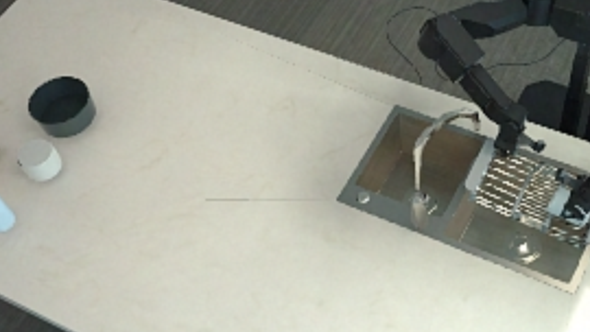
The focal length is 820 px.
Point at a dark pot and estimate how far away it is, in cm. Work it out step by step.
Position in the image: (64, 112)
Opposite edges: (35, 121), (89, 94)
Span in pixels = sqrt((89 - 35)^2 + (121 - 94)^2) = 60 px
True span: about 19.5 cm
Distance = focal length * true span / span in pixels = 820 * 19.5 / 60 = 266.5 cm
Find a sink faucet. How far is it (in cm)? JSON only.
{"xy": [418, 221], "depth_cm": 234.2}
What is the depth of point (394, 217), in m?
2.409
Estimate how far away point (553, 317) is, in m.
2.208
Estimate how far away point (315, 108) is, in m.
2.648
